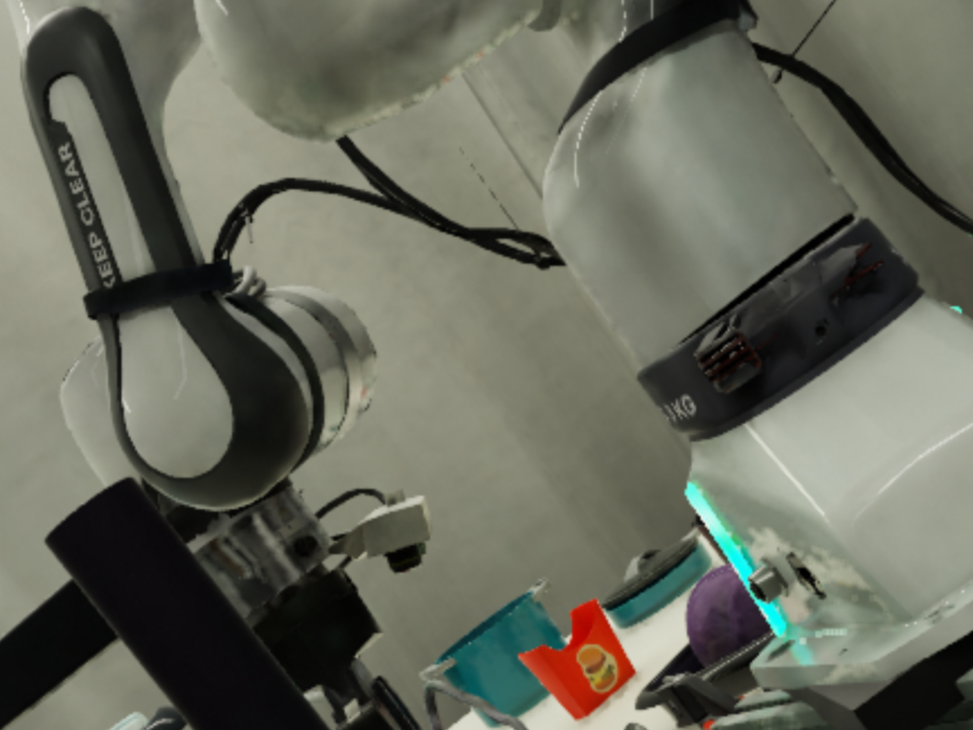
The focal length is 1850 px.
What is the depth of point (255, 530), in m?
1.05
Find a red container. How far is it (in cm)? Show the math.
Location: (570, 672)
Edges: (547, 690), (614, 634)
Apparent size = sqrt((614 - 547)^2 + (690 - 634)^2) = 87 px
Physical size: about 7.0 cm
Depth = focal length * physical size / apparent size = 1850 * 7.0 / 87 = 148.9 cm
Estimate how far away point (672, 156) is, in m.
0.72
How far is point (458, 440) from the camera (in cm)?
215.0
